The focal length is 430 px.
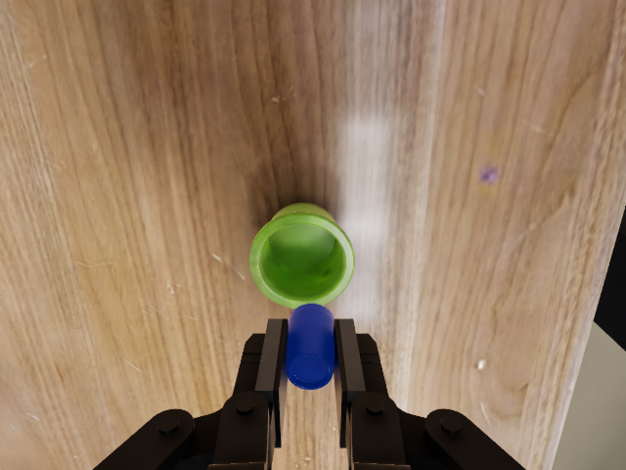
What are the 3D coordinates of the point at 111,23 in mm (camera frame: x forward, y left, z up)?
(201, 94, 99)

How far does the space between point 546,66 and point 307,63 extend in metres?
0.115

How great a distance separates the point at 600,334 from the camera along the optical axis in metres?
1.312

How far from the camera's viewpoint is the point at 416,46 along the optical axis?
0.673 feet

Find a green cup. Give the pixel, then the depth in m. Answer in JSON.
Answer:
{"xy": [290, 274], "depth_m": 0.238}

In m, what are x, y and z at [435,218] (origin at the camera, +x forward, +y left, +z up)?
(0.238, -0.068, 0.009)

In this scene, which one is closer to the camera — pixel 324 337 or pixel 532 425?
pixel 324 337

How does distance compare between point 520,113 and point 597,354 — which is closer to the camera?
point 520,113

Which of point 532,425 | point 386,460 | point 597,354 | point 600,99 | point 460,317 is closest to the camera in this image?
point 386,460

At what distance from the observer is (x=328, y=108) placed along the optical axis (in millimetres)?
216

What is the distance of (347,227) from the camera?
0.240 meters

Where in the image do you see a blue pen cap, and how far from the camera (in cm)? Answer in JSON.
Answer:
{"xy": [305, 372], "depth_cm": 14.6}

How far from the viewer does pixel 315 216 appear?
0.200 meters

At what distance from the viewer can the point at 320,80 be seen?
0.211 metres

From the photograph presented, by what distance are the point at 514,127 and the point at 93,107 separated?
0.212 meters

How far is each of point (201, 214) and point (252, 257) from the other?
0.159 feet

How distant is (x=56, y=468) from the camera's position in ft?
1.020

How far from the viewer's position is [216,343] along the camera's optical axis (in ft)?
0.885

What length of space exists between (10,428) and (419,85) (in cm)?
34.2
